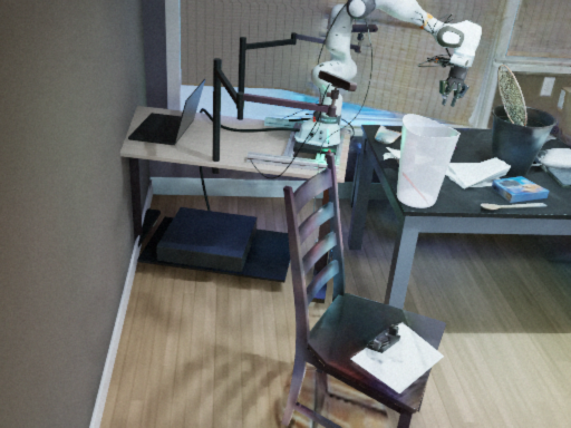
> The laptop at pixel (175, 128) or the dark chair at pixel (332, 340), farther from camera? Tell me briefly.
The laptop is the more distant one.
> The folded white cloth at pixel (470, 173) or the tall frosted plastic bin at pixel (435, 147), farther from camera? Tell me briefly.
The folded white cloth is the more distant one.
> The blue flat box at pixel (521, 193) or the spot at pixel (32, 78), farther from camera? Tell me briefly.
The blue flat box at pixel (521, 193) is the more distant one.
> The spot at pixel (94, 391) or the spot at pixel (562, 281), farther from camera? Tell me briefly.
The spot at pixel (562, 281) is the more distant one.
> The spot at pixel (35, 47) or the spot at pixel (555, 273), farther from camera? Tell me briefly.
The spot at pixel (555, 273) is the more distant one.
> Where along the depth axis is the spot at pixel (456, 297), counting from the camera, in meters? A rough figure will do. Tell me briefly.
3.3m.
